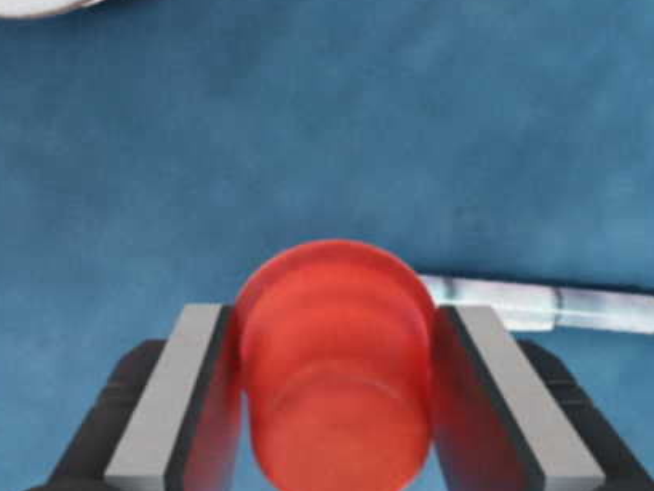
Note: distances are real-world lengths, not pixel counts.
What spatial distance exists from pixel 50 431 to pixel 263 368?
13.6 cm

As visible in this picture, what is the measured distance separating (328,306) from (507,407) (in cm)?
2.7

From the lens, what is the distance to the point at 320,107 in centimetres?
14.9

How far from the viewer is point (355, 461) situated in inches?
2.91

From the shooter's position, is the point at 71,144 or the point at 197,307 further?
the point at 71,144

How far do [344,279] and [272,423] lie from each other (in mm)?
23

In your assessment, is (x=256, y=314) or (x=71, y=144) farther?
(x=71, y=144)

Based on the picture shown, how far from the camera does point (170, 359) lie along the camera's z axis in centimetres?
6.9

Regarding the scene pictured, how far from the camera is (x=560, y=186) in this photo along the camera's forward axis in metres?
0.157

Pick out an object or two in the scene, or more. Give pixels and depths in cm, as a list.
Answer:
- small red tapered cylinder (342,437): 7.3 cm

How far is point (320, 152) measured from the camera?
0.503 ft

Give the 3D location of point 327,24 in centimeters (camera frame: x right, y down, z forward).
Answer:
(0.0, -5.2, 14.3)

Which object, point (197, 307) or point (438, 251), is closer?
point (197, 307)

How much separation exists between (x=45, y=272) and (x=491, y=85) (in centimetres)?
12.7

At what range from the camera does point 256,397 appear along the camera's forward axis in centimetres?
7.4

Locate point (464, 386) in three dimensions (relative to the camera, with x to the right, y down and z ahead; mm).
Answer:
(16, 16, 72)

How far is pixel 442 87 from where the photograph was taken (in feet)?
0.485

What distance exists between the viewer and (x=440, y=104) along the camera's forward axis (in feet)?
0.490
